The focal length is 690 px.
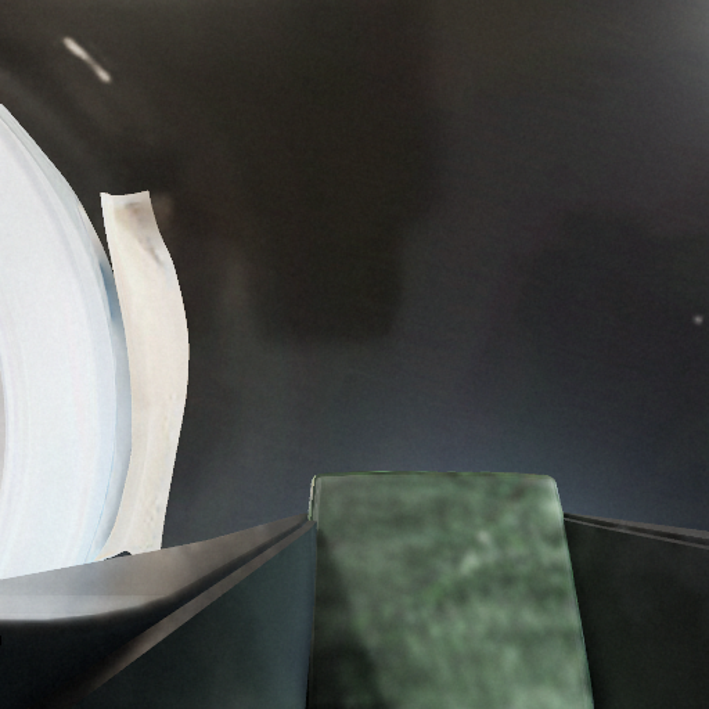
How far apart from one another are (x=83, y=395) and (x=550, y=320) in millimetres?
105

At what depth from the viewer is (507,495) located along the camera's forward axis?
81 mm

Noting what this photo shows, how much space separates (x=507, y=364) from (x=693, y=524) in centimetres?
6.0

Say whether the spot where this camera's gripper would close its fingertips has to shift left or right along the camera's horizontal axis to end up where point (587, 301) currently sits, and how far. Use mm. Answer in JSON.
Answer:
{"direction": "right", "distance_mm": 46}

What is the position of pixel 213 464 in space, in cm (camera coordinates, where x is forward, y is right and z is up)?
(16.4, -3.4, -2.6)

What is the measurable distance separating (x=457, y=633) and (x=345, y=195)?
11.2 cm

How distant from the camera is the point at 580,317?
0.537 ft

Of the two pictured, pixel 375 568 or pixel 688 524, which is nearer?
pixel 375 568

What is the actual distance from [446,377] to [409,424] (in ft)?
0.047

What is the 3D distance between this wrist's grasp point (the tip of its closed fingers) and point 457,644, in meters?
0.019

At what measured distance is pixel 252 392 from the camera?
6.44 inches

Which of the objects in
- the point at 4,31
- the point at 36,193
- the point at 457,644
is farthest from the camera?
the point at 4,31

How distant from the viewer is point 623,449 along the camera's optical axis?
0.544 feet

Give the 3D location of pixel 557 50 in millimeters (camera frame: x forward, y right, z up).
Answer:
(160, 47, 70)

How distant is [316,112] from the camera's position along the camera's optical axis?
0.160 meters

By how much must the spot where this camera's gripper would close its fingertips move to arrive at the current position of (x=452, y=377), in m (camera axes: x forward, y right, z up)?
(0.074, 0.014, 0.019)

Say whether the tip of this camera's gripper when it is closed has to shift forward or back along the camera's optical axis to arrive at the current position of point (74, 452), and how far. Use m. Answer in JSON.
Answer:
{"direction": "forward", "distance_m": 0.050}

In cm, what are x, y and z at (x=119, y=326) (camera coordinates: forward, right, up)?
(15.8, -5.4, 0.7)

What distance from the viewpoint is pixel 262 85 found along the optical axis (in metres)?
0.159

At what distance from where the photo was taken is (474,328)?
0.163 metres

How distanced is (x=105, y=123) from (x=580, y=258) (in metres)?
0.115

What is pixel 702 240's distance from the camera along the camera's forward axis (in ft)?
0.535

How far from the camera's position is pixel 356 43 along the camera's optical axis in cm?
15.9

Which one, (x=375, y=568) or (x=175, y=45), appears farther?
(x=175, y=45)

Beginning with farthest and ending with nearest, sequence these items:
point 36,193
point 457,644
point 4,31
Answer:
point 4,31 → point 36,193 → point 457,644

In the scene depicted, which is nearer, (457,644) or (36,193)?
(457,644)
